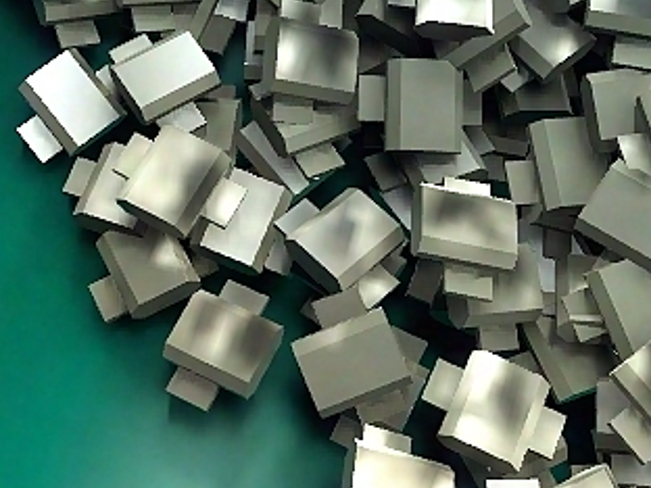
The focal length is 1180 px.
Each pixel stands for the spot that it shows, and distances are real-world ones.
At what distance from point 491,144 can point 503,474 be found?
0.123 feet

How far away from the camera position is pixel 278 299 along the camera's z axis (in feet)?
0.448

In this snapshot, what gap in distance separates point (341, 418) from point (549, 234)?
31mm

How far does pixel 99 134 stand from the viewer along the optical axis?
5.36 inches

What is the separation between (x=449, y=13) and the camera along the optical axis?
12.7cm

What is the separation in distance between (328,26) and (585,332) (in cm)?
4.5

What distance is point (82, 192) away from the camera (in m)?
0.133

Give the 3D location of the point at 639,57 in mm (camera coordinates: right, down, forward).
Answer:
(33, -20, 128)

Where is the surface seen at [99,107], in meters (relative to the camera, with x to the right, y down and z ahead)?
(-0.026, -0.016, 0.135)

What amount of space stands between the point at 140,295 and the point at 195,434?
0.055 ft

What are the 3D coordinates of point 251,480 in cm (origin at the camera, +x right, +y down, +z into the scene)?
(-0.8, 2.6, 12.8)

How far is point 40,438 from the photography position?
126 mm

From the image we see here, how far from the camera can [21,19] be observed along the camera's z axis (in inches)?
5.74

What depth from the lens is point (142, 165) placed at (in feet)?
0.403

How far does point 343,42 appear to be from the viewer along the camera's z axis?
132 mm

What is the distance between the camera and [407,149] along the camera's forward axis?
0.424ft
